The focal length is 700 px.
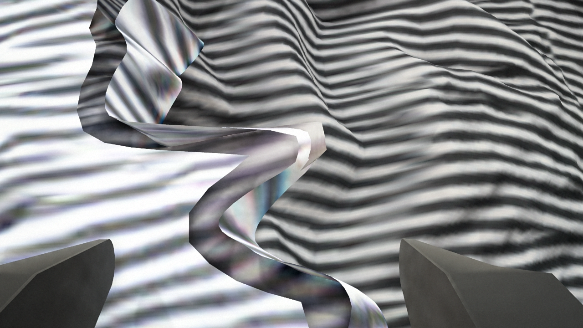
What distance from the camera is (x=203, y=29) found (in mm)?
232

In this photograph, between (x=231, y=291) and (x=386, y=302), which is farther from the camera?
(x=386, y=302)

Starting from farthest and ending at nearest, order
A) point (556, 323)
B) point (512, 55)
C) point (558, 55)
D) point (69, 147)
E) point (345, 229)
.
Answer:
1. point (558, 55)
2. point (512, 55)
3. point (345, 229)
4. point (69, 147)
5. point (556, 323)

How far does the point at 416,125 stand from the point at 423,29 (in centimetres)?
5.0

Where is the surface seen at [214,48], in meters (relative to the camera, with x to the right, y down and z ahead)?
(-0.025, -0.037, 0.226)

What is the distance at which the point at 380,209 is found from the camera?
0.195 metres

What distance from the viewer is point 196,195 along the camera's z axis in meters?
0.130

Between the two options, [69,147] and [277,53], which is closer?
[69,147]

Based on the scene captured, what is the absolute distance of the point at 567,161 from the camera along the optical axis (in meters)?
0.211

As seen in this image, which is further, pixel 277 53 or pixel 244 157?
pixel 277 53

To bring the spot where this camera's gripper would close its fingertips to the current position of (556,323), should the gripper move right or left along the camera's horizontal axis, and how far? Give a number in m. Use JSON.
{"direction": "right", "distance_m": 0.031}

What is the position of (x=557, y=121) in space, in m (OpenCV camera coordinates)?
(0.082, -0.013, 0.216)

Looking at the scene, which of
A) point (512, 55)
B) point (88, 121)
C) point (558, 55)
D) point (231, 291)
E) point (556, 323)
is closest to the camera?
point (556, 323)

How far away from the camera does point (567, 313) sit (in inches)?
2.72

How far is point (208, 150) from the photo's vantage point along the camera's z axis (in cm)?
14.4

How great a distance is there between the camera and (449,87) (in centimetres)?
20.8

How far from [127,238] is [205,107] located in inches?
3.49

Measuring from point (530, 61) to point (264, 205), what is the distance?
13.5 centimetres

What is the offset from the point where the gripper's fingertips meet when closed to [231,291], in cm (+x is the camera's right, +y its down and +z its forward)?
(-0.4, 0.7, 0.3)

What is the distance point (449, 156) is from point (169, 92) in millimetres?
80

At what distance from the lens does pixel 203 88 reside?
21.0cm

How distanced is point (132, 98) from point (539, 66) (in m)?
0.142

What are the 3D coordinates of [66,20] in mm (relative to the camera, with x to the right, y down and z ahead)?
(-51, -32, 159)

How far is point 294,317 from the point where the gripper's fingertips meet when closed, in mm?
12

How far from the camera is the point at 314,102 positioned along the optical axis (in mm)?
204

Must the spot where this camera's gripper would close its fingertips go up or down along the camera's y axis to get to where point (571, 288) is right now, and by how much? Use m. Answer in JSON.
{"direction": "down", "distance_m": 0.019}

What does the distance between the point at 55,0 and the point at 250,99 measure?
0.067 m
